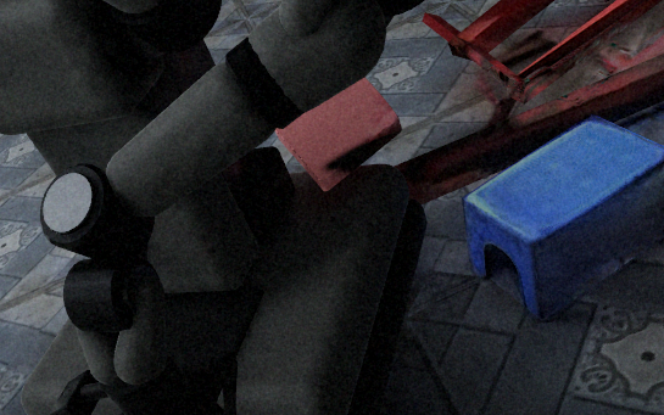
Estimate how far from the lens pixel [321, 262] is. 929 mm
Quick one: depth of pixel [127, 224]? 515 mm
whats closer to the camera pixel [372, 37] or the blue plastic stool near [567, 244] pixel [372, 37]
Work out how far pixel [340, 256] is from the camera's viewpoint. 926 mm
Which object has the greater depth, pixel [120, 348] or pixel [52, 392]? pixel [52, 392]
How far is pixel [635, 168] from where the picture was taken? 966 mm
